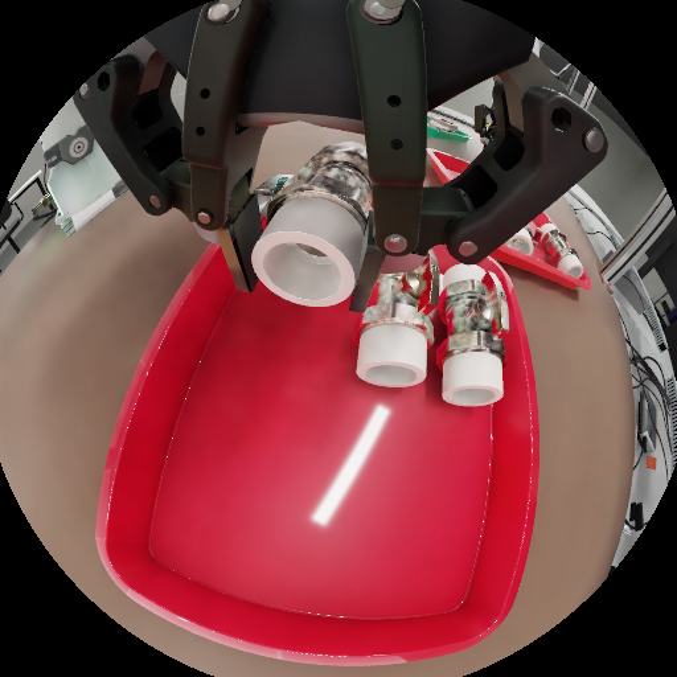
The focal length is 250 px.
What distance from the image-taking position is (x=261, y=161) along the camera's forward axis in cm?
31.6

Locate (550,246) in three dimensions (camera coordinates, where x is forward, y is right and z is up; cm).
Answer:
(27.6, 34.0, 14.7)

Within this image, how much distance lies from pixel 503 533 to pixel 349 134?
693 mm

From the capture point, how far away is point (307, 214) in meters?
0.076

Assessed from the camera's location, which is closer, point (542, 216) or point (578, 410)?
point (578, 410)

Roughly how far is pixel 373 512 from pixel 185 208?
0.567 feet

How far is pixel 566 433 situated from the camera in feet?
0.515

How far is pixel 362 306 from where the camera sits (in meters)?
0.096

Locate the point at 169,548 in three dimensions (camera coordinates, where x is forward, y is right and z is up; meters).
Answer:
(0.090, -0.106, -0.132)

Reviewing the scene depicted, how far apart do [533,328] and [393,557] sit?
9.91 inches

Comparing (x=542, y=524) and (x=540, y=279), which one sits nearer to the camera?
(x=542, y=524)

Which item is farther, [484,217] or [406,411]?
[406,411]

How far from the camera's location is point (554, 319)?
226 millimetres

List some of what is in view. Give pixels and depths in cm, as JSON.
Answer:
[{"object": "pipe fitting", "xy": [476, 291], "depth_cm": 15.1}]

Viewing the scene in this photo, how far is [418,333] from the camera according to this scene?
0.437ft

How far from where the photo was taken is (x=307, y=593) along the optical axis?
0.298 ft

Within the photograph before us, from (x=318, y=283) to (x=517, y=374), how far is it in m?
0.157

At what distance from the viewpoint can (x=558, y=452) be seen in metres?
0.147
